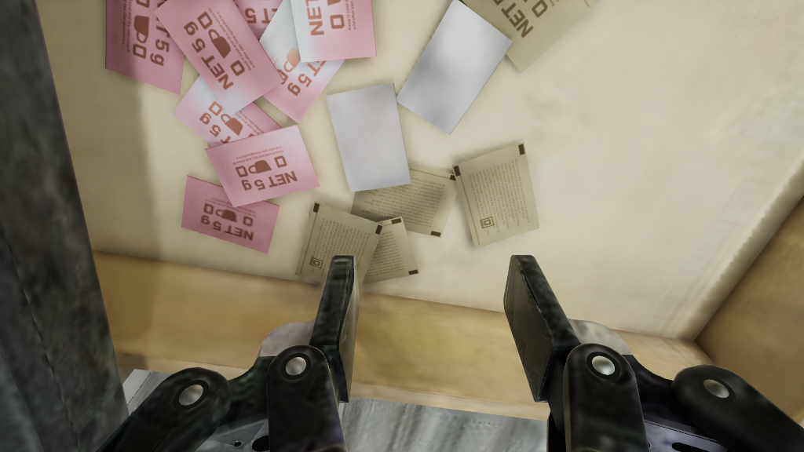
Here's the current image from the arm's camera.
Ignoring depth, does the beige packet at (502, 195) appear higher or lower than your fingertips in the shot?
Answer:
The beige packet at (502, 195) is higher in the shot.
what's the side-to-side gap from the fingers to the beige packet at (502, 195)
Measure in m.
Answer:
To line the gripper up with the beige packet at (502, 195), it needs to move 0.053 m right.
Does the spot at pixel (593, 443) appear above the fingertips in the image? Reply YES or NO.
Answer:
NO.
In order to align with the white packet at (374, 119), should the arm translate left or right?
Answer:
With the gripper as reference, the white packet at (374, 119) sits to the left.
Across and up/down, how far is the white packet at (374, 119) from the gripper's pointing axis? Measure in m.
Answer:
The in-plane displacement from the gripper axis to the white packet at (374, 119) amounts to 0.026 m left and 0.020 m up.
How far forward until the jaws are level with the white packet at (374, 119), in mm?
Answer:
In the gripper's forward direction, the gap from the tips to the white packet at (374, 119) measures 115 mm.
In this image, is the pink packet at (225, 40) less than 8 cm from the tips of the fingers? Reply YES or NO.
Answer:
NO.
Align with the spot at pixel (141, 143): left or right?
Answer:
Compared with the jaws, the spot at pixel (141, 143) is off to the left.
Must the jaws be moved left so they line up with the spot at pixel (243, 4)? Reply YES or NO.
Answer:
YES.
